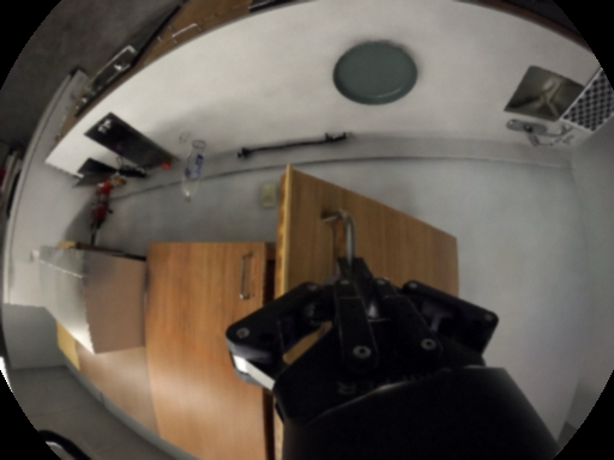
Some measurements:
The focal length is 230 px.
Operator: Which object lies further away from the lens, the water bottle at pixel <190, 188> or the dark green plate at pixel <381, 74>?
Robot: water bottle
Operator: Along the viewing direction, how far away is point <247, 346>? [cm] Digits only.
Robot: 7.7
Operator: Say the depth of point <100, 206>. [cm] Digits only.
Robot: 117.5
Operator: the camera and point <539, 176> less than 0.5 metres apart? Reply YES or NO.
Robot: NO
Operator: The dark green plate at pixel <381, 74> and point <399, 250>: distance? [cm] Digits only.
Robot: 57.9
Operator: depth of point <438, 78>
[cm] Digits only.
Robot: 53.4
